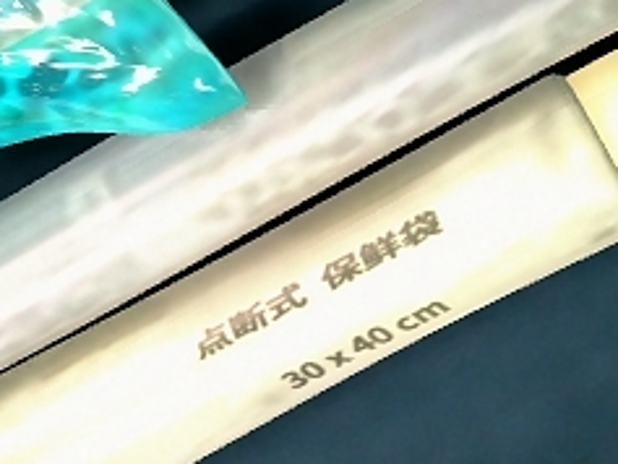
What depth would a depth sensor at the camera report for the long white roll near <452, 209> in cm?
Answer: 36.1 cm
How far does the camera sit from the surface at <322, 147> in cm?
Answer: 35.2 cm
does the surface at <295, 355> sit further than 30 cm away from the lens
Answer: yes
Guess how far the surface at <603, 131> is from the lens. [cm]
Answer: 35.8 cm
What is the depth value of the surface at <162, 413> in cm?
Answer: 37.8 cm
